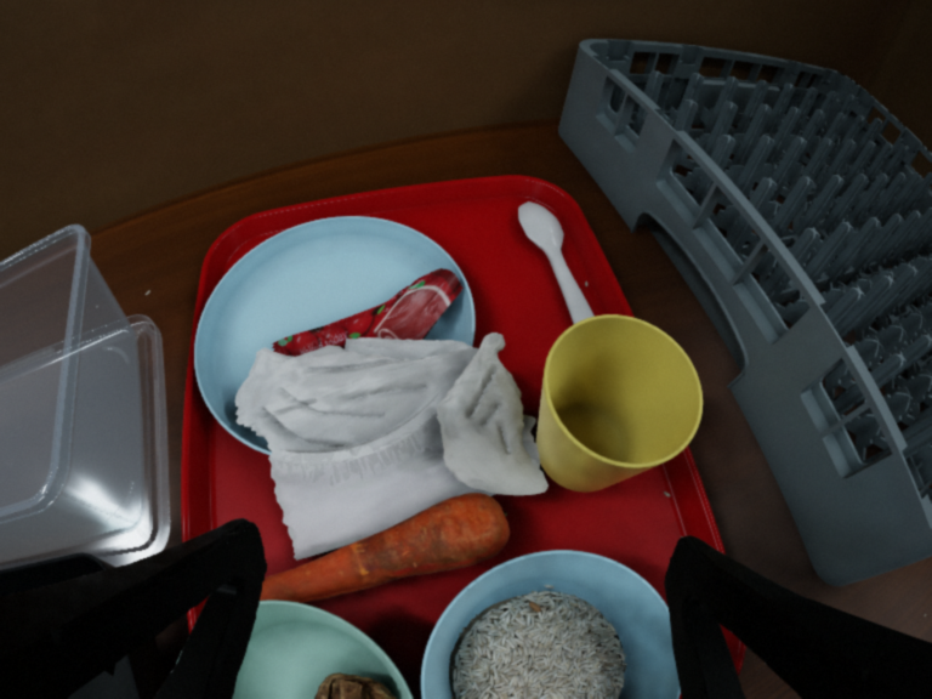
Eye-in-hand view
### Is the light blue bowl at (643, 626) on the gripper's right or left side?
right

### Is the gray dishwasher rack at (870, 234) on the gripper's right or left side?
right

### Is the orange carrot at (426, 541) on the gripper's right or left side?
left

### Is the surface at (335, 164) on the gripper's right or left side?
left

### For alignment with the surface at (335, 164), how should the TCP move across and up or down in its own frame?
left by 13.7 cm and up by 10.6 cm

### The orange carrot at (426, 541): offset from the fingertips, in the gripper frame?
left by 2.3 cm, down by 8.3 cm and forward by 9.9 cm

